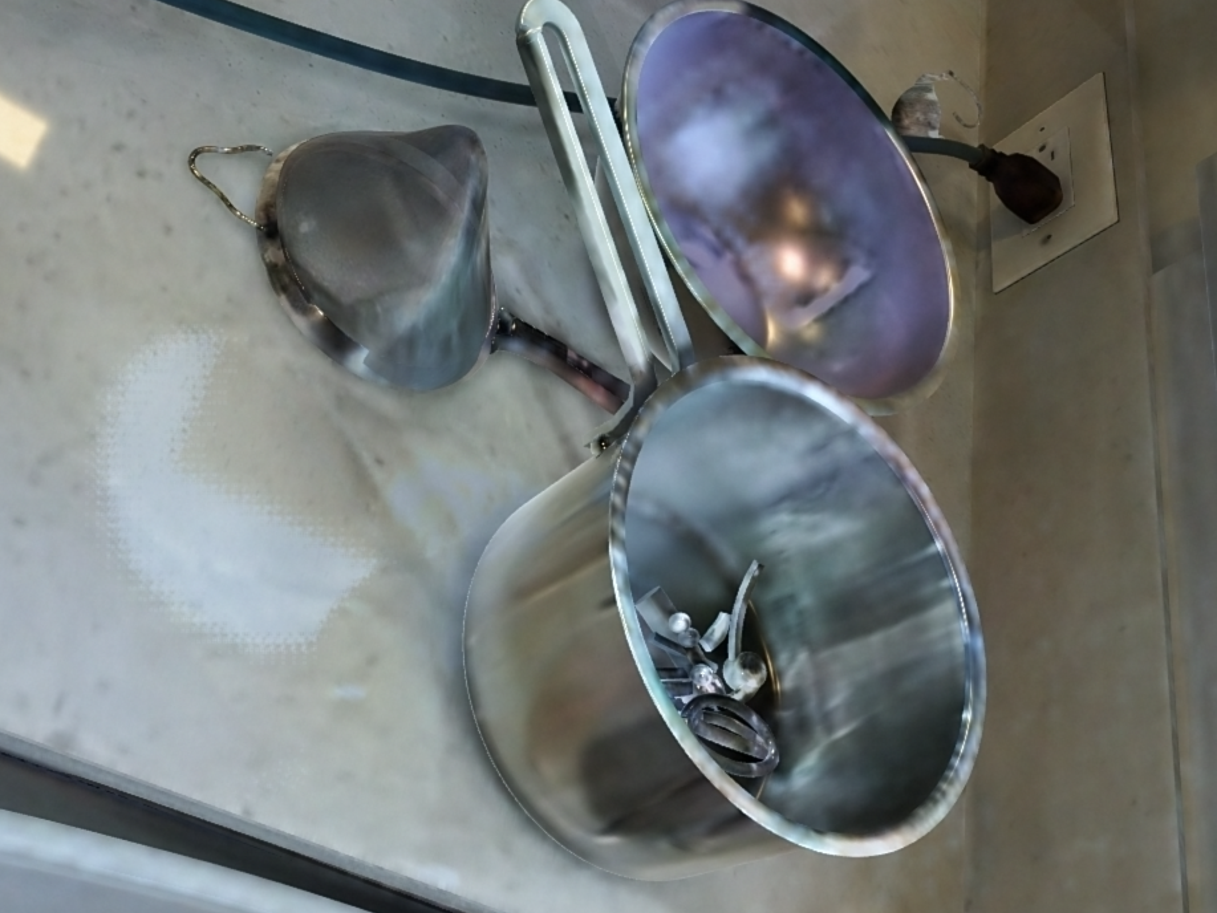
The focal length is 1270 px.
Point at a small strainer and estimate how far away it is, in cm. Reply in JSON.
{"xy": [389, 251], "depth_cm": 45.1}
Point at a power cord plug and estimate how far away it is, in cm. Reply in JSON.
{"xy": [1019, 195], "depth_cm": 71.8}
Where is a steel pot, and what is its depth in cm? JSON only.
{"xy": [909, 636], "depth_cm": 48.7}
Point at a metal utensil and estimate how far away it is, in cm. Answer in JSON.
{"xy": [710, 694], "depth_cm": 49.4}
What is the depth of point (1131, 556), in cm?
58.7
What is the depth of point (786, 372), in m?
0.45
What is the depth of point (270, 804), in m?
0.40
